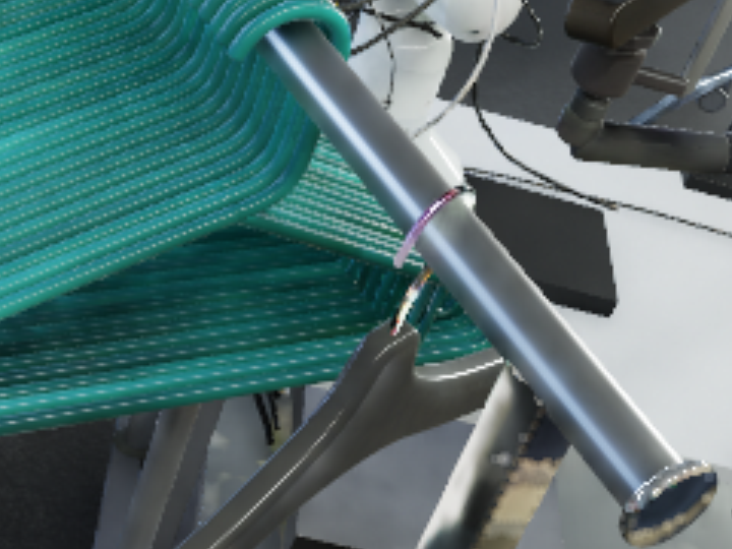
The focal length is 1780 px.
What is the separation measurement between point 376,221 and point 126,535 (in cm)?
134.4

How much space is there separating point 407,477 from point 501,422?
1.737 meters

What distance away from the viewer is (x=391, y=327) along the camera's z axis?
2.289 ft

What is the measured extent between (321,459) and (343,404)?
0.024m

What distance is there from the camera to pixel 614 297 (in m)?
2.120

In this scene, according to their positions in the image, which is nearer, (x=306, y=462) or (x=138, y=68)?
(x=306, y=462)

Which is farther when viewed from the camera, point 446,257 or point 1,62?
point 1,62

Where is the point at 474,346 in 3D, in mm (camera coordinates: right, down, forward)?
(58, 39, 962)

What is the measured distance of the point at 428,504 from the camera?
2.327m

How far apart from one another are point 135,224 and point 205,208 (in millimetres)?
32

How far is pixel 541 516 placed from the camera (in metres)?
2.375

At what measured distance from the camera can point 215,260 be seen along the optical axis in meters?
0.946

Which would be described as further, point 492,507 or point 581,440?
point 492,507

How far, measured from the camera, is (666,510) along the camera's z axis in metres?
0.574

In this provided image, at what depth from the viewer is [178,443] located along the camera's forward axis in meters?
2.065

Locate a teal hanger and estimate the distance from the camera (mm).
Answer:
(257, 108), 804 mm

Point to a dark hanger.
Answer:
(376, 367)

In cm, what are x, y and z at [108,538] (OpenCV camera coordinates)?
(-36.5, 37.3, 252.8)

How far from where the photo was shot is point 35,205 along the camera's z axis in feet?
2.579

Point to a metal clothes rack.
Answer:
(526,437)
